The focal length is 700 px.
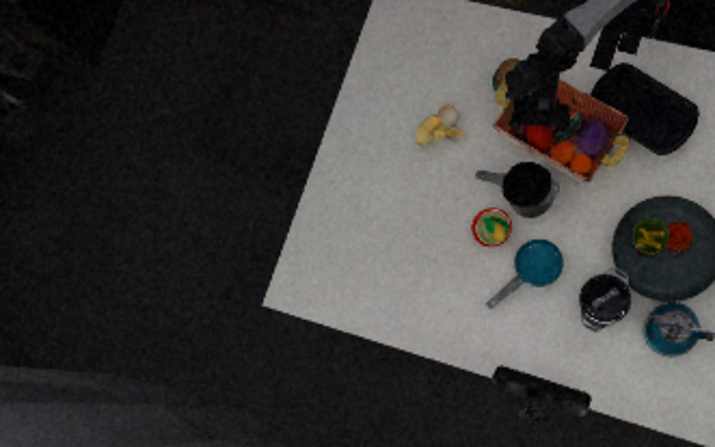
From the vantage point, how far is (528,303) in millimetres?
1604

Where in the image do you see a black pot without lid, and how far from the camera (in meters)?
(536, 188), 1.668 meters

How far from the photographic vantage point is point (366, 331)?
1.701m

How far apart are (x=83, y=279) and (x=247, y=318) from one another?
27.65 inches

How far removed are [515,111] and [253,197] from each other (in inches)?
56.72

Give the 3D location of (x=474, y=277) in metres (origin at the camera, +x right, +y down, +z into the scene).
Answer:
(0.280, 0.130, 1.659)

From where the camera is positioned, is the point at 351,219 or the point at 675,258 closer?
the point at 675,258

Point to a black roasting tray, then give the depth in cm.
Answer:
[618, 87], 168.0 cm

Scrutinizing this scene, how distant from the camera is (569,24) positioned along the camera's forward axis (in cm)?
139.0

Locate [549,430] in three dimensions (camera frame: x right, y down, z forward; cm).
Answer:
(63.4, 68.7, 221.6)

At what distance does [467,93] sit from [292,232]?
56.6 centimetres

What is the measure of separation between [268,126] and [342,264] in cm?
120.5

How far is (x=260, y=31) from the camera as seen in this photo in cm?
296.2

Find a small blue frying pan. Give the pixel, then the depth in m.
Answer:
(543, 271), 1.612 m

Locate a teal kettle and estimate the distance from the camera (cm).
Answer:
(659, 318), 139.9 cm

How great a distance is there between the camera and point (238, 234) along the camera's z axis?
2744mm

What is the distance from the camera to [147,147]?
116.62 inches

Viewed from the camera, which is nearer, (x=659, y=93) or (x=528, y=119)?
(x=528, y=119)

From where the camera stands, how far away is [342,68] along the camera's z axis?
9.223 ft

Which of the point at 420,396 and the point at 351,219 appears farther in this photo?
the point at 420,396

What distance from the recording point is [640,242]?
1481mm
